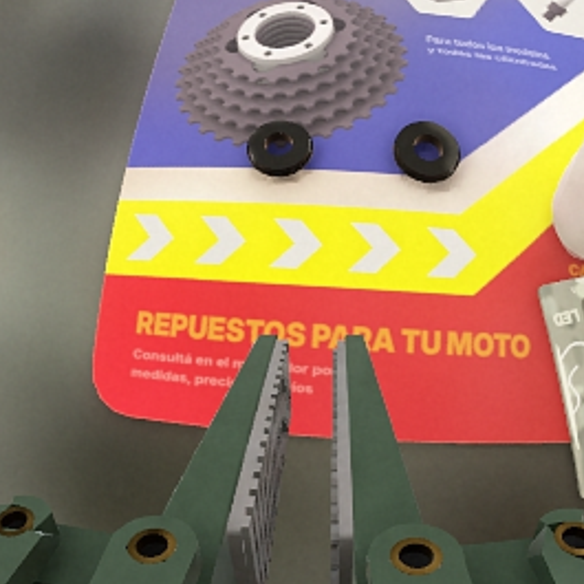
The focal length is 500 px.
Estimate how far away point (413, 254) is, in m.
0.29
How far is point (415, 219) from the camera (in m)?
0.30
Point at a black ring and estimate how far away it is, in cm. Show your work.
Position in the image: (439, 139)
Edges: (392, 152), (460, 152)
Size in pixels = 460 - 392 = 68 px
Actual size ~ 4.3 cm
Distance from the camera = focal length * actual size / size in pixels = 500 * 4.3 / 68 = 31.6 cm
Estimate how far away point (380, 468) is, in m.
0.07
